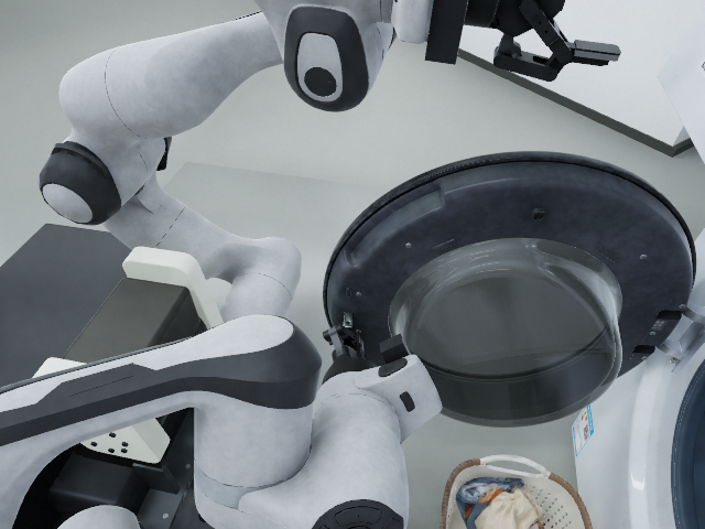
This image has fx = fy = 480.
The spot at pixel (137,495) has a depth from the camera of 74.1 cm.
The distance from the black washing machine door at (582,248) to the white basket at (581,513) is 49.4 cm.
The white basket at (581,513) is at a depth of 77.6 cm.
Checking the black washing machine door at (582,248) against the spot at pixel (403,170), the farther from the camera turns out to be the spot at pixel (403,170).
